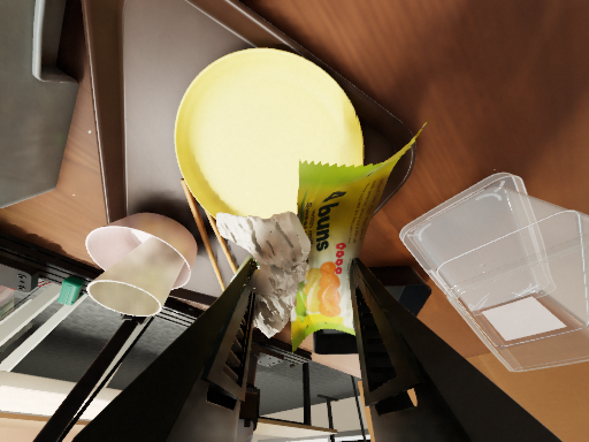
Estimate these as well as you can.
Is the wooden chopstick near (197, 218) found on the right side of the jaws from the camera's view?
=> Nope.
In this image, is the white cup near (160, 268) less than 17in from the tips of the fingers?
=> Yep.
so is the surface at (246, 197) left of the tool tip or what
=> Yep.
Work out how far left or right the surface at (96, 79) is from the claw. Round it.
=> Left 17cm.
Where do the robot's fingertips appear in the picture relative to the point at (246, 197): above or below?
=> Below.
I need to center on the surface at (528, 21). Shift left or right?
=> Right.
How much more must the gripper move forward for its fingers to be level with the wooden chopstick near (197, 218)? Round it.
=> 12cm.
